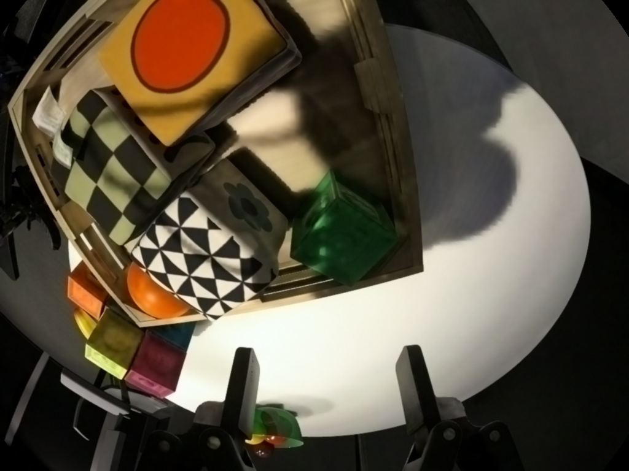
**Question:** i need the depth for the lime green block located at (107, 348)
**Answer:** 19.1 cm

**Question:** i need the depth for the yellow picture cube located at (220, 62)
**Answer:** 8.5 cm

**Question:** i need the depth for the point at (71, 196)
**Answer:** 11.0 cm

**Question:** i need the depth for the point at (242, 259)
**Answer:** 14.0 cm

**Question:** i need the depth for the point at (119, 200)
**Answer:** 11.5 cm

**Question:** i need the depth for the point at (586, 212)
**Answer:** 22.2 cm

